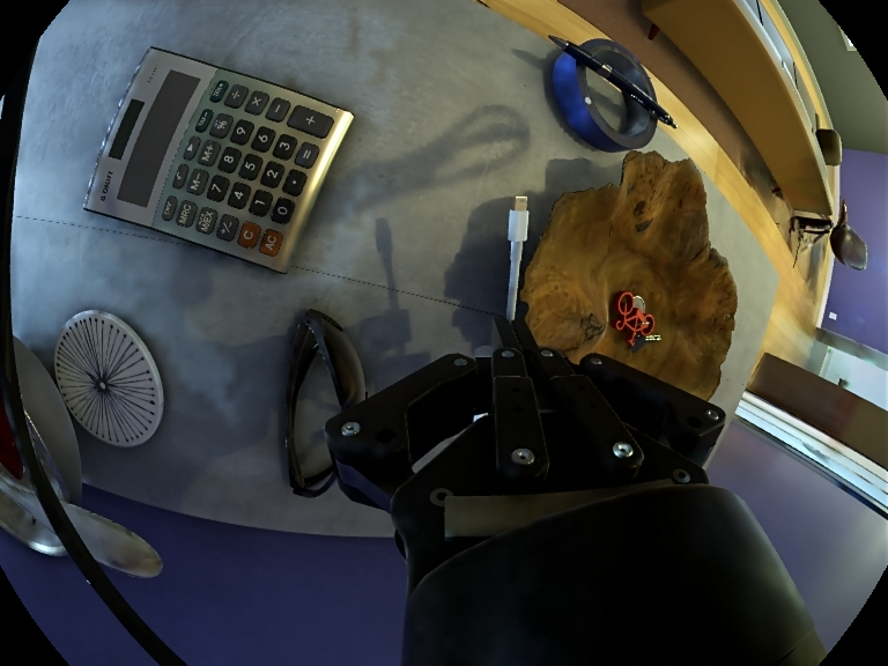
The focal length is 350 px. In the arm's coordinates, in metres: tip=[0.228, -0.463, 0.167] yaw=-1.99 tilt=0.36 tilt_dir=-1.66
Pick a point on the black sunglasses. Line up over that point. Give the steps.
Black sunglasses: at (325, 330)
Spot straight below the gripper: (458, 304)
Offset right in the picture ≈ -0.088 m
Offset up in the picture ≈ -0.004 m
Picture right, in the arm's axes = (cos(yaw), sin(yaw)) = (cos(-1.99), sin(-1.99)) = (-0.407, -0.913)
Picture up, in the arm's axes = (-sin(yaw), cos(yaw)) = (0.913, -0.407)
Move = offset right × picture right + offset up × picture up = -0.088 × (-0.407, -0.913) + (-0.004) × (0.913, -0.407) = (0.032, 0.082) m
New position = tip + move = (0.228, -0.463) + (0.032, 0.082) = (0.260, -0.381) m
Distance to move = √(0.032² + 0.082²) = 0.088 m
Lined up before moving (within 0.02 m)? 0.088 ≥ 0.02, so no
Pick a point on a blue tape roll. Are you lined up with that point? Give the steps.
Blue tape roll: at (567, 94)
Spot straight below the gripper: (458, 304)
Offset right in the picture ≈ 0.077 m
Offset up in the picture ≈ 0.157 m
Picture right, in the arm's axes = (cos(yaw), sin(yaw)) = (cos(-1.99), sin(-1.99)) = (-0.407, -0.913)
Picture up, in the arm's axes = (-sin(yaw), cos(yaw)) = (0.913, -0.407)
Move = offset right × picture right + offset up × picture up = 0.077 × (-0.407, -0.913) + 0.157 × (0.913, -0.407) = (0.112, -0.134) m
New position = tip + move = (0.228, -0.463) + (0.112, -0.134) = (0.340, -0.597) m
Distance to move = √(0.112² + (-0.134)²) = 0.175 m
Lined up (within 0.02 m)? 0.175 ≥ 0.02, so no
